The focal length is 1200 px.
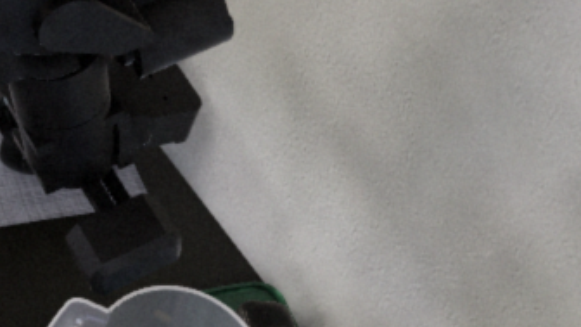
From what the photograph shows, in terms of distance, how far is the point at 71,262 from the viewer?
0.99 m

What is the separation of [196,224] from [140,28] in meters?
0.43

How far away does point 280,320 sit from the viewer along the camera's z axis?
3.124 feet

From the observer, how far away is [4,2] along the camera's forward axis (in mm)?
591

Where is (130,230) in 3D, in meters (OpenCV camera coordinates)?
(-0.097, 0.041, 0.726)

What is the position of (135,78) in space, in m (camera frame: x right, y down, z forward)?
(-0.098, -0.053, 0.762)

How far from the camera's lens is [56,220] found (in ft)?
3.34

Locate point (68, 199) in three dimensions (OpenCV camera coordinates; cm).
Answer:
(-19.2, 3.1, 103.5)

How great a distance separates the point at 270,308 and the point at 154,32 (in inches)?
13.43

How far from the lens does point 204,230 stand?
3.485 feet

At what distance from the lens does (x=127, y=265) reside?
71.9 centimetres

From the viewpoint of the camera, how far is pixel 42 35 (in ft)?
2.00

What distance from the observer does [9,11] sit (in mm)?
595

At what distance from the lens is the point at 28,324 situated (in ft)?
3.09

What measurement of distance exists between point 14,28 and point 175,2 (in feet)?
0.36
